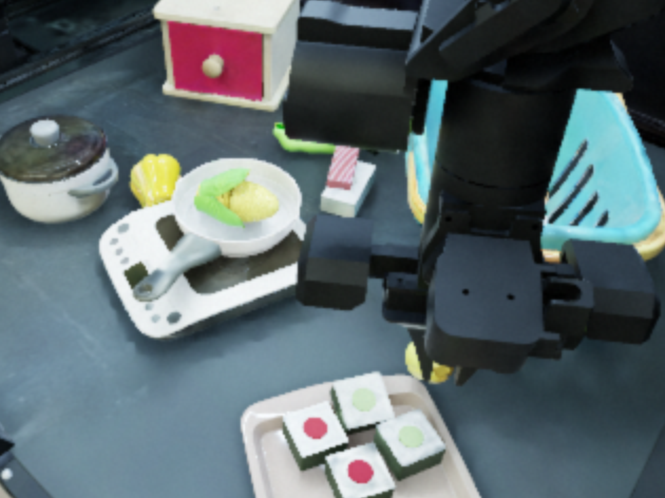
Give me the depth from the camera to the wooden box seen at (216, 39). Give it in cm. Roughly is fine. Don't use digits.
Eighty centimetres

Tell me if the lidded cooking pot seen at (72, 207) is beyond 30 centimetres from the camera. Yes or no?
Yes

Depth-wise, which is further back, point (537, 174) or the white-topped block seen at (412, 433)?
The white-topped block seen at (412, 433)

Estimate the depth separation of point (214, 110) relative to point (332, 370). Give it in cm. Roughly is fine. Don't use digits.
Twenty-seven centimetres

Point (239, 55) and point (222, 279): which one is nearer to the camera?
Point (222, 279)

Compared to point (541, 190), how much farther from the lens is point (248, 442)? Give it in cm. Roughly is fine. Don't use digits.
Sixteen centimetres

